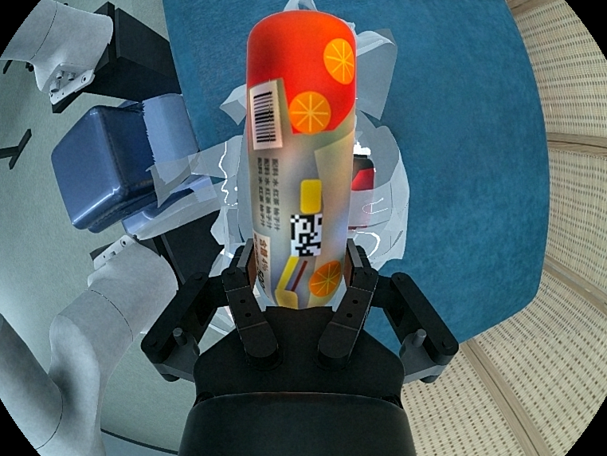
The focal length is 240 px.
[INFO] measured depth of the bottle at (302,43): 8.6 cm.
[INFO] the spot at pixel (485,406) camera distance: 53.1 cm.
[INFO] distant one of the spot at pixel (130,150), the spot at pixel (326,232): The spot at pixel (130,150).
[INFO] distance from camera to the spot at pixel (279,37): 8.5 cm.
[INFO] distance the spot at pixel (279,37) to the bottle at (302,43): 1.2 cm.
[INFO] the spot at pixel (511,386) camera distance: 50.6 cm.
